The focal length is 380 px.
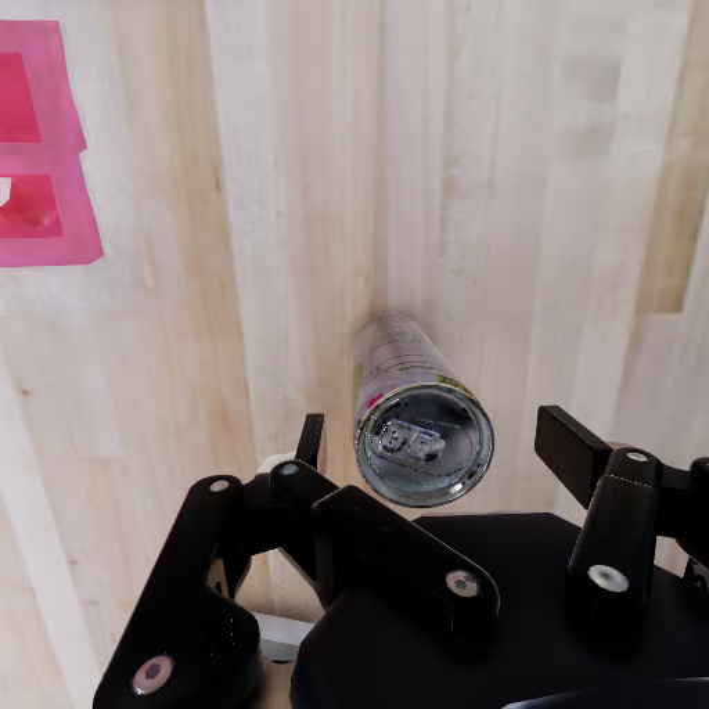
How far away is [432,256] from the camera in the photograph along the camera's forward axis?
25.2 cm

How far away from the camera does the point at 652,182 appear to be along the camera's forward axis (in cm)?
24.1

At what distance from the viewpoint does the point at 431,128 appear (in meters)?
0.230

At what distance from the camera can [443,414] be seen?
13.9cm

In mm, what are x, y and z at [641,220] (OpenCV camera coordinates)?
(186, -87, 248)

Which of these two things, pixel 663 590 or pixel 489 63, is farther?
pixel 489 63

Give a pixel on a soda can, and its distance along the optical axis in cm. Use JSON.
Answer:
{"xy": [405, 403], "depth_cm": 13.8}

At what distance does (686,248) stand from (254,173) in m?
0.285

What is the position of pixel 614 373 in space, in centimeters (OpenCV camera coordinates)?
(18.9, 1.4, 27.8)

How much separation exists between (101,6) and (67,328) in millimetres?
190

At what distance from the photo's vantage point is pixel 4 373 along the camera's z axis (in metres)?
0.270

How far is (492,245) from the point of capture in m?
0.251

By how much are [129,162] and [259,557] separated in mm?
305

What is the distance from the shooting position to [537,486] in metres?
0.305

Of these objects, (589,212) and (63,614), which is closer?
(589,212)

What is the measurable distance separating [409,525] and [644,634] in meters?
0.041

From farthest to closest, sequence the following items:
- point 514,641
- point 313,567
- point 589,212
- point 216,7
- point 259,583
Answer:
point 259,583 > point 589,212 > point 216,7 > point 313,567 > point 514,641

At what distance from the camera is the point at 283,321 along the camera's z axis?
26.3 cm
